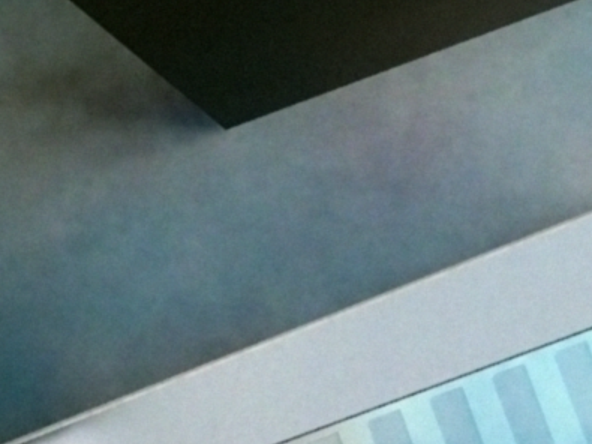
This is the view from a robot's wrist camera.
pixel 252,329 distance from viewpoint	77.9 centimetres
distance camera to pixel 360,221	77.7 centimetres
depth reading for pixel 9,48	82.2 centimetres
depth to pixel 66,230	80.3 centimetres
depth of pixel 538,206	76.2 centimetres
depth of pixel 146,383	78.5 centimetres
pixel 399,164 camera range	77.7 centimetres
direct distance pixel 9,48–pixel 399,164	37.9 centimetres
